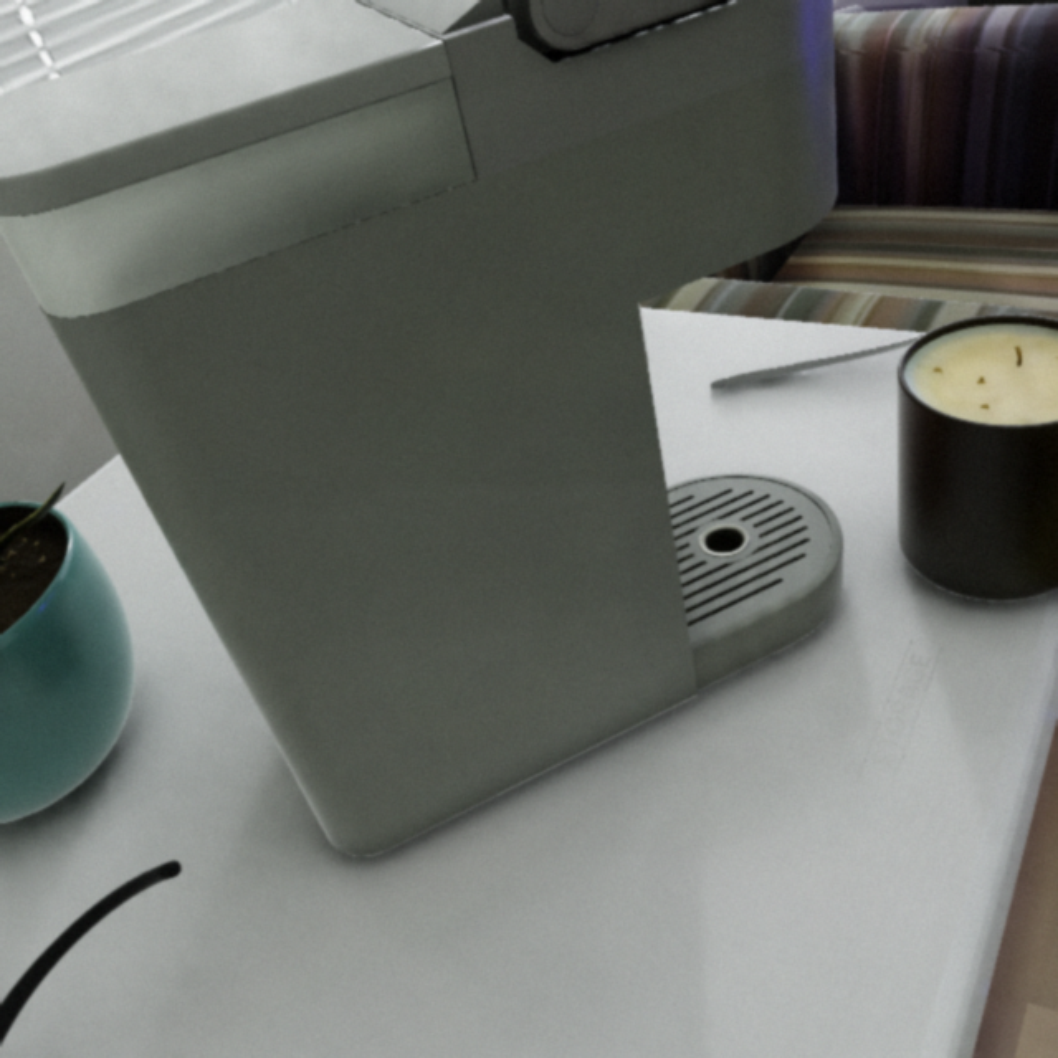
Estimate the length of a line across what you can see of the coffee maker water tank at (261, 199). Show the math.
True size ≈ 12.4 cm
Endpoints: (23, 273), (464, 137)
Size in pixels = sqrt((464 - 23)^2 + (273 - 137)^2) = 461 px
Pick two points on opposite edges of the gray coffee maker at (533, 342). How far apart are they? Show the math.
True size ≈ 25.2 cm
Endpoints: (167, 542), (836, 179)
Size in pixels = sqrt((836 - 167)^2 + (542 - 179)^2) = 761 px
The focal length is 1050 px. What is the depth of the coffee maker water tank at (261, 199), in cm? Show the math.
Distance = focal length * true size / size in pixels = 1050 * 12.4 / 461 = 28.2 cm
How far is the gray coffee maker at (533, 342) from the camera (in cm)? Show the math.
Distance = focal length * true size / size in pixels = 1050 * 25.2 / 761 = 34.8 cm
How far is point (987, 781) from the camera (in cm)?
40.9
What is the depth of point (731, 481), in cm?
53.7
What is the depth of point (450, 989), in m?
0.39
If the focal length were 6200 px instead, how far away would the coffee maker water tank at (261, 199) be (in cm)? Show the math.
Distance = focal length * true size / size in pixels = 6200 * 12.4 / 461 = 166.8 cm
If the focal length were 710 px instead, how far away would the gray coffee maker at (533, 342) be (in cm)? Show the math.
Distance = focal length * true size / size in pixels = 710 * 25.2 / 761 = 23.5 cm
